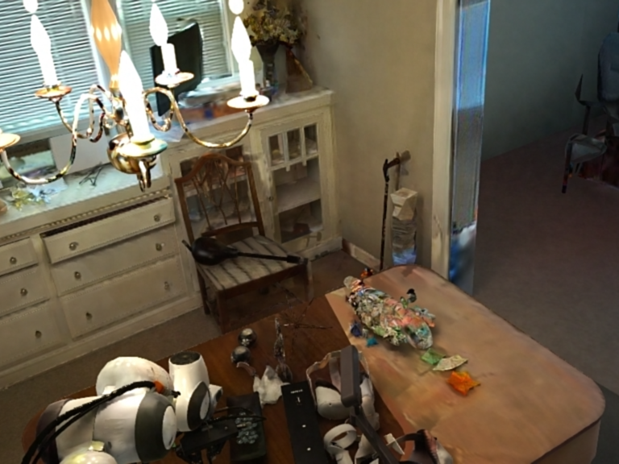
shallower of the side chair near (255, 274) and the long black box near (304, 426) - the long black box
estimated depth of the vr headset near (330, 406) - 6.1 ft
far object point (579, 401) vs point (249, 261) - point (249, 261)
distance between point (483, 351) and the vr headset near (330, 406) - 1.9 ft
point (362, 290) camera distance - 7.9 ft
